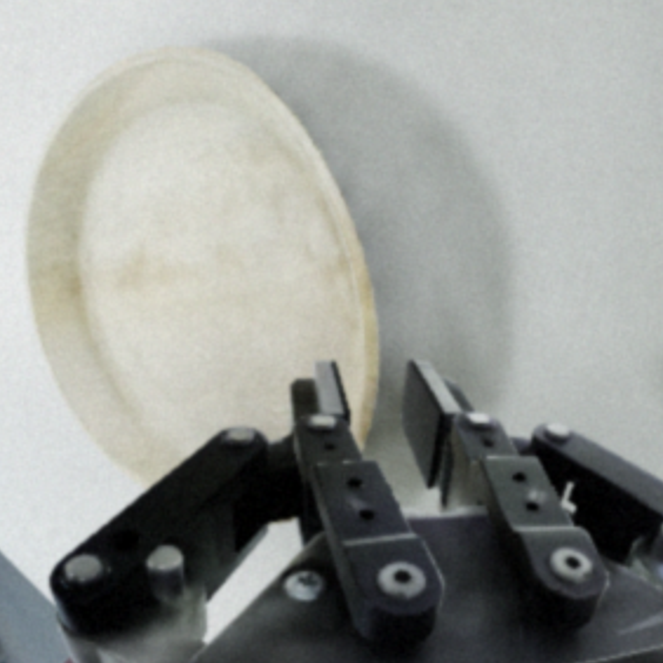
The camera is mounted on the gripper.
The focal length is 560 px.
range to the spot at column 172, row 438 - 32.8 centimetres
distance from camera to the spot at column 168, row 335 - 30.7 centimetres
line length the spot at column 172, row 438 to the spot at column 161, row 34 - 23.2 centimetres
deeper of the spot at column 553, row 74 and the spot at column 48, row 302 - the spot at column 48, row 302
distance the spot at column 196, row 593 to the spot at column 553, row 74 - 18.8 centimetres
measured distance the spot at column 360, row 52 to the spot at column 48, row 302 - 24.5 centimetres
